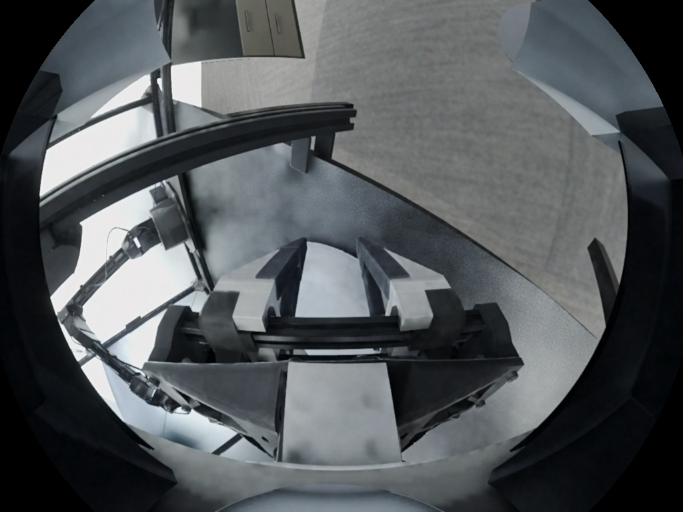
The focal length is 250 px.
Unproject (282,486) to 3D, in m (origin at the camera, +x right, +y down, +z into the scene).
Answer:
(-0.004, 0.014, 0.010)

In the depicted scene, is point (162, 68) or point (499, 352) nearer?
point (499, 352)

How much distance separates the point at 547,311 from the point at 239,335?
0.534 feet

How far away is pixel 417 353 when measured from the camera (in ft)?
0.312

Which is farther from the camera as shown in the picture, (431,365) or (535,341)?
(535,341)

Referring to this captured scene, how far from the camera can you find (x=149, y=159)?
8.9cm

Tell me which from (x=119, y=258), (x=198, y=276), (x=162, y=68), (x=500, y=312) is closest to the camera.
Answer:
(x=500, y=312)

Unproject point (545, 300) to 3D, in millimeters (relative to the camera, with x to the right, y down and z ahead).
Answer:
(119, 26, 107)

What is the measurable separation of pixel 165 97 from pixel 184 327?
515 mm

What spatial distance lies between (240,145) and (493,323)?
163 millimetres

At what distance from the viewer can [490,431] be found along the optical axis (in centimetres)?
18.3

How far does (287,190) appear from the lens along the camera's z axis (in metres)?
0.224

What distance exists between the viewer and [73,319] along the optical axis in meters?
0.303

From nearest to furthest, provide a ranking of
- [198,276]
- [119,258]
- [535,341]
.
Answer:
[535,341]
[119,258]
[198,276]

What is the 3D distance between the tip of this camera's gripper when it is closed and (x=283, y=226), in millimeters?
109

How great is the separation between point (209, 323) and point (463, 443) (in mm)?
338

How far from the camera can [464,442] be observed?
224 millimetres

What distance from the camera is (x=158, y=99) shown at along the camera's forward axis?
419 millimetres

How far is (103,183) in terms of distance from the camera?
0.074m

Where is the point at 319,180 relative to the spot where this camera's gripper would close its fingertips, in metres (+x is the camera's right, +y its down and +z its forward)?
(-0.011, -0.050, 0.021)

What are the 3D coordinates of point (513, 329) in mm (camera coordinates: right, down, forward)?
(114, 48, 129)

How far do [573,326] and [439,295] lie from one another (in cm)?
10.6

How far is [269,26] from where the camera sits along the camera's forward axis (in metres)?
0.709

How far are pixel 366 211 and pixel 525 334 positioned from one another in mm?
141

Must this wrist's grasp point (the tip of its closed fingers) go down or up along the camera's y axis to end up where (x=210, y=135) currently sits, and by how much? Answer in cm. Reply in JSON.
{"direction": "up", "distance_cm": 5.6}

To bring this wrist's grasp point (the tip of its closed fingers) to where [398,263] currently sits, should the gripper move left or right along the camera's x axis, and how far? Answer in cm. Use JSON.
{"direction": "right", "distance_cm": 3.4}

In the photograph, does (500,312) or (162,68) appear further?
(162,68)
